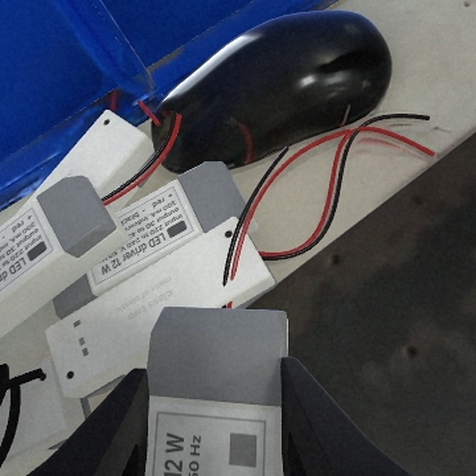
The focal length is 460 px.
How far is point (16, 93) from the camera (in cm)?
21.7
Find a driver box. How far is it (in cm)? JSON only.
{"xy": [187, 204], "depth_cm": 19.0}
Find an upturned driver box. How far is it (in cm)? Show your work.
Position in the image: (119, 332)
Edges: (56, 372), (257, 250)
Apparent size = sqrt((257 - 56)**2 + (372 - 250)**2) = 235 px
Physical size ~ 9.2 cm
Depth = focal length * physical size / apparent size = 460 * 9.2 / 235 = 18.0 cm
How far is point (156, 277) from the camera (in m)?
0.183
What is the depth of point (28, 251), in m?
0.178
